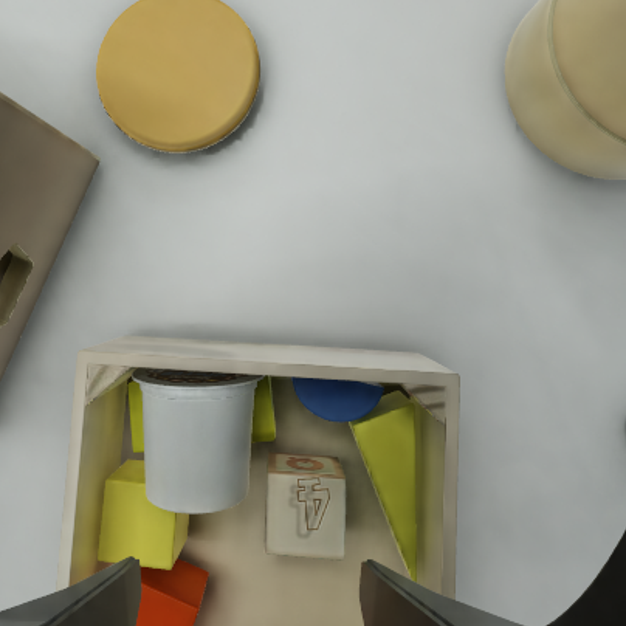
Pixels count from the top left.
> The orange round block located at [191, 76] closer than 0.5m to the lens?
Yes.
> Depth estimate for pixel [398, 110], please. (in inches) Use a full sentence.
From where the picture was taken, pixel [398, 110] is about 10.5in away.
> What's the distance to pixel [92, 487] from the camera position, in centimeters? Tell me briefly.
The distance from the camera to pixel [92, 487] is 22.7cm.
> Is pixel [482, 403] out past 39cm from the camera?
No.
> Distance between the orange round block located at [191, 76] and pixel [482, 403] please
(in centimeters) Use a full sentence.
The segment joining the orange round block located at [191, 76] and pixel [482, 403] has a length of 19.1cm.
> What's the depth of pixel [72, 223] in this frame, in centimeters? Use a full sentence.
From where the picture was taken, pixel [72, 223] is about 26.3cm away.
